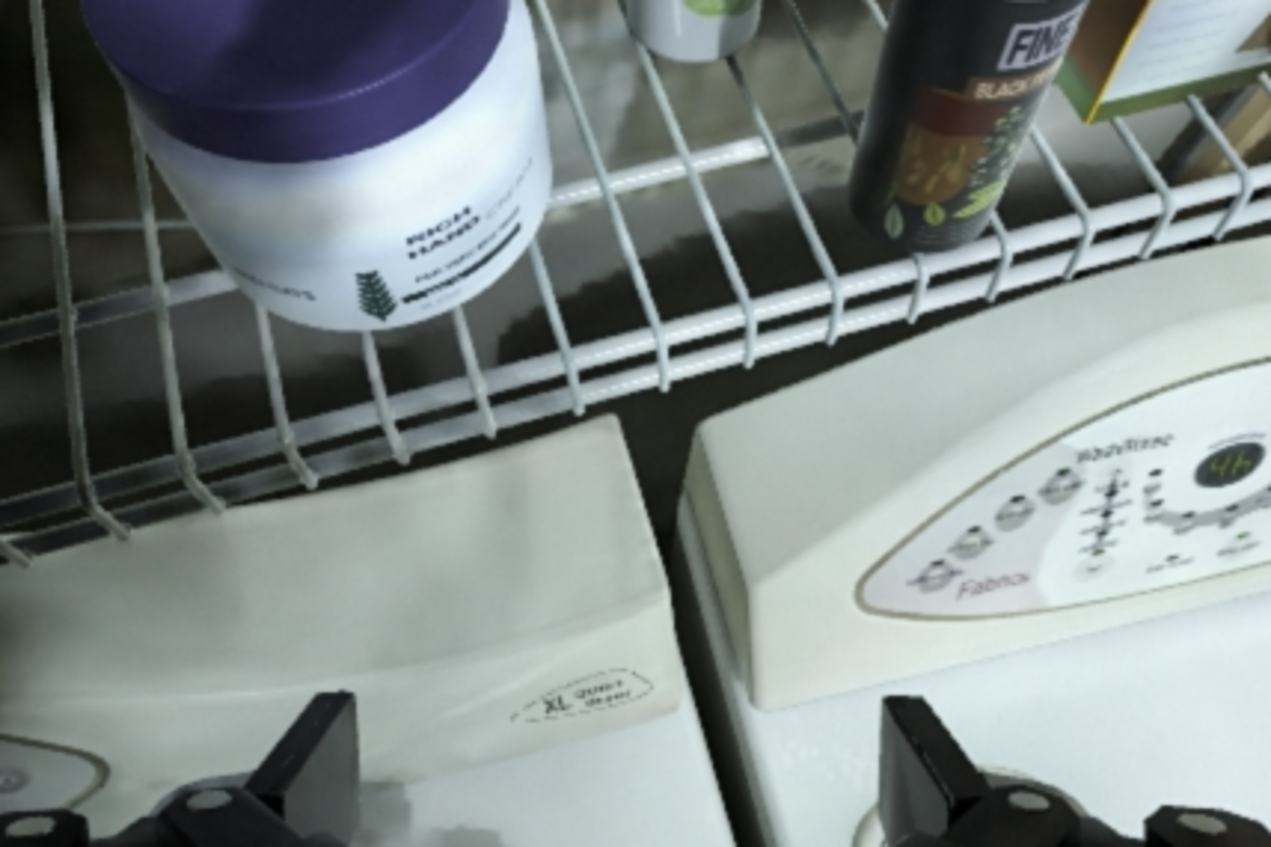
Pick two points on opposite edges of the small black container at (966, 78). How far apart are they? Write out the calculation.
True span: about 4.0 cm
Edge pixels: (887, 18), (1048, 91)
Span in the image = sqrt((1048 - 887)^2 + (91 - 18)^2) = 177 px
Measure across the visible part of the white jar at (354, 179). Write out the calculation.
True span: about 8.8 cm
Edge pixels: (197, 231), (546, 118)
Span in the image = sqrt((546 - 197)^2 + (231 - 118)^2) = 367 px
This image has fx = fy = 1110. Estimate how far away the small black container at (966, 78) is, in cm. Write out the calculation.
Distance from the camera = focal length * true span / span in the image = 1110 * 4.0 / 177 = 25.1 cm
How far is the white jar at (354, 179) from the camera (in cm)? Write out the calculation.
Distance from the camera = focal length * true span / span in the image = 1110 * 8.8 / 367 = 26.6 cm
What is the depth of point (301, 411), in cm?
90.8
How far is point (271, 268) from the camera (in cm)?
26.7
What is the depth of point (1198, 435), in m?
0.50
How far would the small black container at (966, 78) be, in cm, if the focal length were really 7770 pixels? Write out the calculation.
Distance from the camera = focal length * true span / span in the image = 7770 * 4.0 / 177 = 175.6 cm
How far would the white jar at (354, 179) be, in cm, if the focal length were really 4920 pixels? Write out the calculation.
Distance from the camera = focal length * true span / span in the image = 4920 * 8.8 / 367 = 118.0 cm
